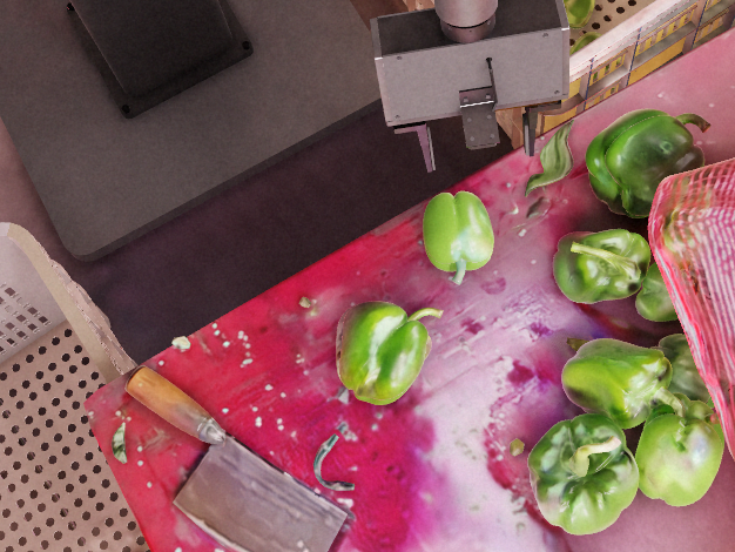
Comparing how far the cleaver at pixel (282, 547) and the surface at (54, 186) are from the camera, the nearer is the cleaver at pixel (282, 547).
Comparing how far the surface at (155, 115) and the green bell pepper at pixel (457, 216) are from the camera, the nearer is the green bell pepper at pixel (457, 216).
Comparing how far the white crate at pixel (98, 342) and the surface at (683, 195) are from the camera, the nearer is the surface at (683, 195).
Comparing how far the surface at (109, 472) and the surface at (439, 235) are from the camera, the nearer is the surface at (439, 235).
